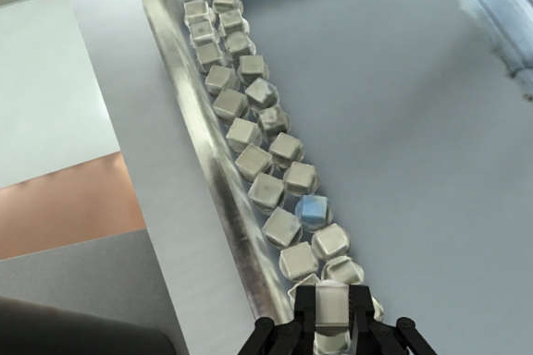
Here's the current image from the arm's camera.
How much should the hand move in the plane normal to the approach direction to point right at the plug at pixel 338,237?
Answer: You'd move 0.008 metres right and 0.014 metres down.
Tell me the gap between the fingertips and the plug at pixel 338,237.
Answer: That's about 0.075 metres.
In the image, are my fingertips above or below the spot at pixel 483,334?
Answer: The fingertips appear above the spot at pixel 483,334 in the image.
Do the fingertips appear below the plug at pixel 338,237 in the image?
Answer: Yes.
